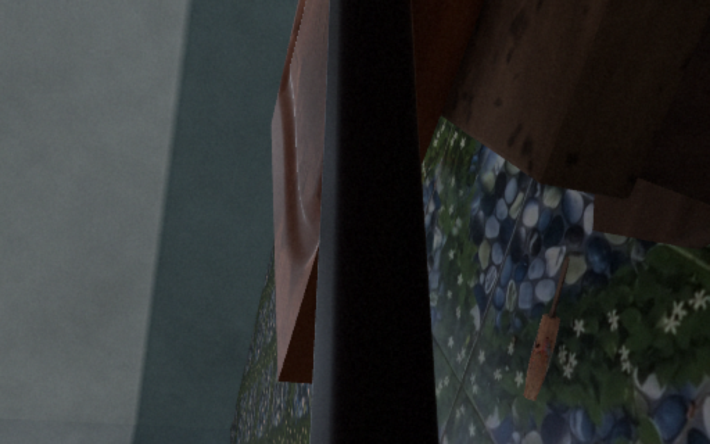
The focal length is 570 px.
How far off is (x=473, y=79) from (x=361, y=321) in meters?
0.07

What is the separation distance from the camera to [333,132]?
0.314 feet

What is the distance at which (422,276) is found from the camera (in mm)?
85

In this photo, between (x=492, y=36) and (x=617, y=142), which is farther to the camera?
(x=492, y=36)

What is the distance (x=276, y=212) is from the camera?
244 millimetres

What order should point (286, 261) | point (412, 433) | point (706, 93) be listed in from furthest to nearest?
point (286, 261)
point (706, 93)
point (412, 433)

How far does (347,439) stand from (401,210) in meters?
0.03

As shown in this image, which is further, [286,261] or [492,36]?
[286,261]

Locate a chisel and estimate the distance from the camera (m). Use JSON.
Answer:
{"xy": [531, 382], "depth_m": 0.744}

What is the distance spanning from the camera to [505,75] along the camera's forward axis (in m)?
0.11

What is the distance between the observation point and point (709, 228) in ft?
0.68

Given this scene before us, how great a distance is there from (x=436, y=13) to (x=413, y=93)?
37 mm

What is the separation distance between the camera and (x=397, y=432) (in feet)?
0.24

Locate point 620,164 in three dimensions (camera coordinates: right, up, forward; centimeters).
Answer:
(4.5, 1.0, 9.6)

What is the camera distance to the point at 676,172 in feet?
0.34

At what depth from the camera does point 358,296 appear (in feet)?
0.26

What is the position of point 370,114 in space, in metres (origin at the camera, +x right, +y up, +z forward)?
(0.003, 0.017, 0.091)
